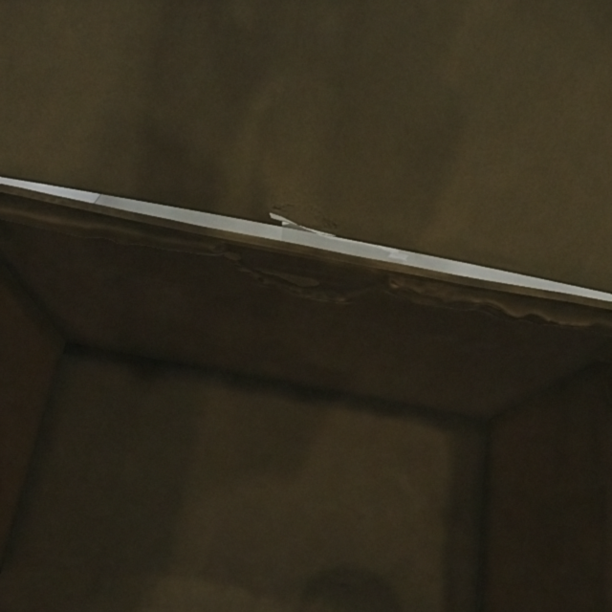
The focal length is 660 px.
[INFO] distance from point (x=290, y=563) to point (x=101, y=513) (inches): 3.6
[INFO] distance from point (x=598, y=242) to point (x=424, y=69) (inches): 2.8
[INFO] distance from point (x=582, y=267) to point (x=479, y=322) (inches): 1.5
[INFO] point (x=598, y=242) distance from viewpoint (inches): 7.5
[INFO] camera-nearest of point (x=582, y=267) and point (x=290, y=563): point (x=582, y=267)
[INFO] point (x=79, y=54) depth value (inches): 6.9
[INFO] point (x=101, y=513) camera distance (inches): 12.2
